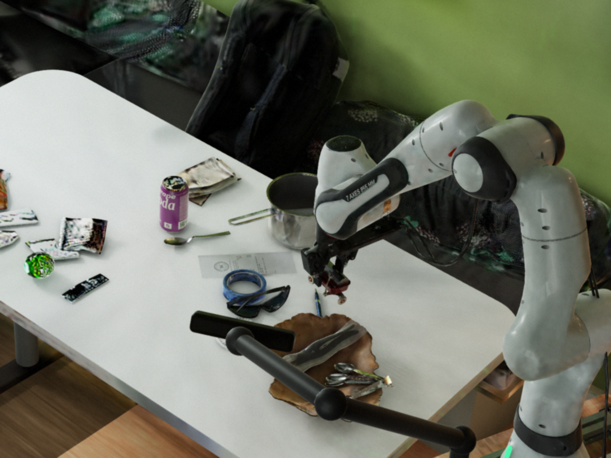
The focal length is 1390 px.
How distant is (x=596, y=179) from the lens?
350.3cm

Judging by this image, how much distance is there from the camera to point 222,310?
3.010m

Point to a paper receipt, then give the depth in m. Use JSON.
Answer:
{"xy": [255, 263], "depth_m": 3.145}

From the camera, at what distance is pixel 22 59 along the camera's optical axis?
4206mm

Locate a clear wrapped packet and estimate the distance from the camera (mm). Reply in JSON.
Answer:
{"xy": [354, 332], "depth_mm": 2912}

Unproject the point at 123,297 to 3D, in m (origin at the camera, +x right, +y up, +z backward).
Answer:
(-0.394, -0.149, -3.019)

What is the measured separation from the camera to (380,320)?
3.022 m

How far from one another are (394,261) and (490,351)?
0.348m

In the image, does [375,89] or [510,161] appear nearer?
[510,161]

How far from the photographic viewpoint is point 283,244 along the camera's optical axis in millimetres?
3199

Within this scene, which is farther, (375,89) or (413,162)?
(375,89)

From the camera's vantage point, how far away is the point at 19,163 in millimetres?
3386

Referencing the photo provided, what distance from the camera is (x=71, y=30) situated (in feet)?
14.065

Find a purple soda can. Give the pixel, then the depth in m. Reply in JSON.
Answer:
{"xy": [171, 213], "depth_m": 3.175}

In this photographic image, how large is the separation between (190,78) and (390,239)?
2.814 feet

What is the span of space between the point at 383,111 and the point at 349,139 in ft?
3.598

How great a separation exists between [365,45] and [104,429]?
125.9cm

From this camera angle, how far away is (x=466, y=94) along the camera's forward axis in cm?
366.8

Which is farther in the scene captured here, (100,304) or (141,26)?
(141,26)

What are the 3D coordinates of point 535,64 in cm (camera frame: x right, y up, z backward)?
(57.5, 41.3, -348.4)
